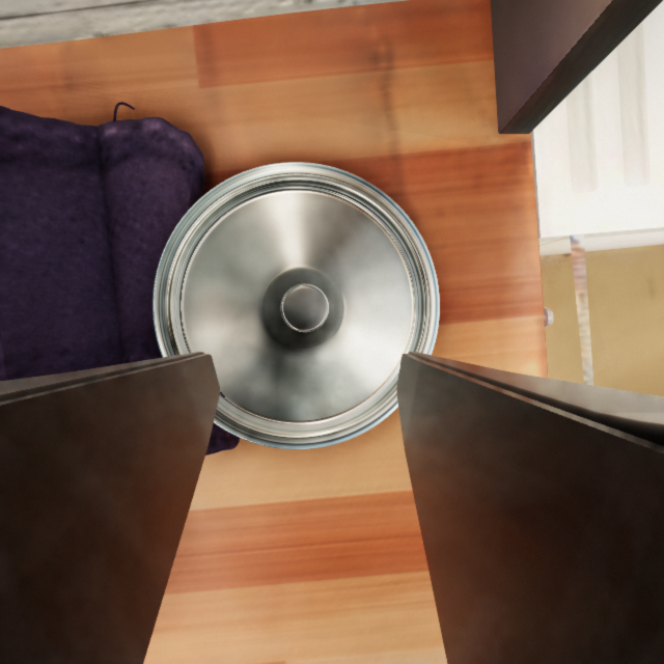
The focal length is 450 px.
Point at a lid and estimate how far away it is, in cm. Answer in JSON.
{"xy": [321, 281], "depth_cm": 14.8}
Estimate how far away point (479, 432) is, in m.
0.05
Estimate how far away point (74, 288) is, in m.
0.14
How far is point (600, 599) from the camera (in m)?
0.03
